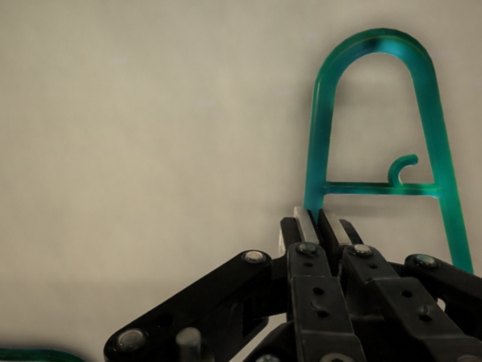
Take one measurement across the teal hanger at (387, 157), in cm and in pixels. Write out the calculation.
True size ≈ 5.7 cm
Opposite edges: (305, 174), (449, 146)
Apparent size = sqrt((449 - 305)^2 + (174 - 146)^2) = 147 px
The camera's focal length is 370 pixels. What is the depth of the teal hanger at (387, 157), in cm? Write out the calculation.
Distance from the camera = focal length * true size / apparent size = 370 * 5.7 / 147 = 14.3 cm
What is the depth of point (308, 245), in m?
0.121
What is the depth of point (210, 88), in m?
0.171
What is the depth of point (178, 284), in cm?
21.9
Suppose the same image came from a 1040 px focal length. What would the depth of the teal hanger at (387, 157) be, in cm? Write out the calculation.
Distance from the camera = focal length * true size / apparent size = 1040 * 5.7 / 147 = 40.3 cm
